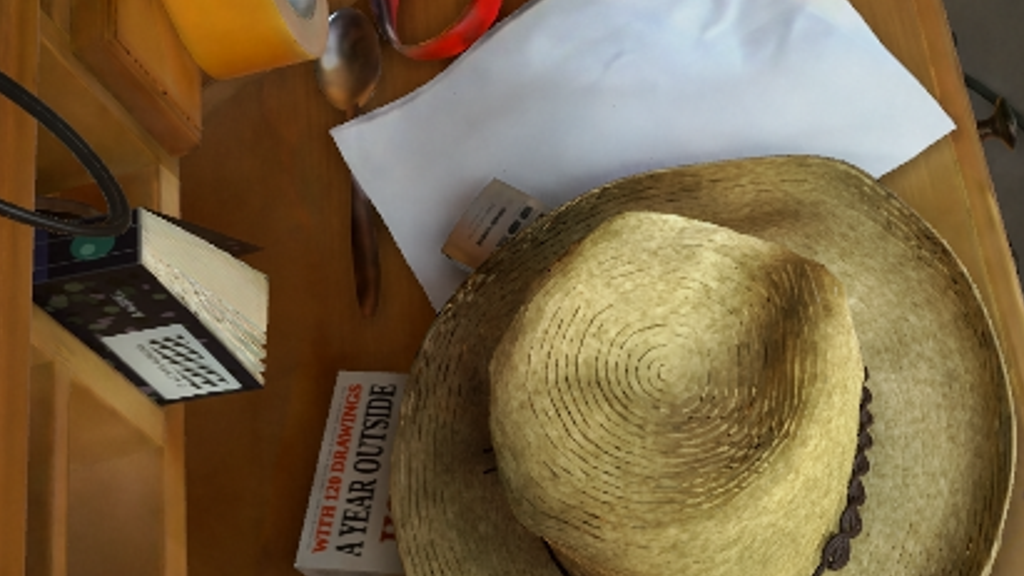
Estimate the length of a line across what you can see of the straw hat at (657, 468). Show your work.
Real size ≈ 29.6 cm
Opposite edges: (391, 468), (1014, 468)
Size in the image = 1014 − 391 = 623 px
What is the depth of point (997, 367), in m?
0.85
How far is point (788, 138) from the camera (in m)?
0.95
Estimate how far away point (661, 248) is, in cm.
78.5
